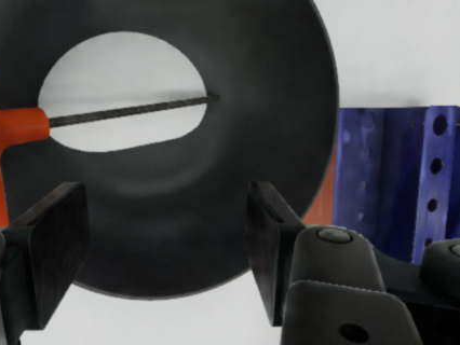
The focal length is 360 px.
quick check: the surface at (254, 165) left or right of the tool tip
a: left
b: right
b
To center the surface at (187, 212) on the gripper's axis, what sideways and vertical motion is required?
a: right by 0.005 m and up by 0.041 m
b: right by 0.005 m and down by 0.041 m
b
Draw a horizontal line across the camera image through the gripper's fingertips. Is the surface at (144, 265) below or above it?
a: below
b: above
a
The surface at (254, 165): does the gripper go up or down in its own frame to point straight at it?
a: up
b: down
b
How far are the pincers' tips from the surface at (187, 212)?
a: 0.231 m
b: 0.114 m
b
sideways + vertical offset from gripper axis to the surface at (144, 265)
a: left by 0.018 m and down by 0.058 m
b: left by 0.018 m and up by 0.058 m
a
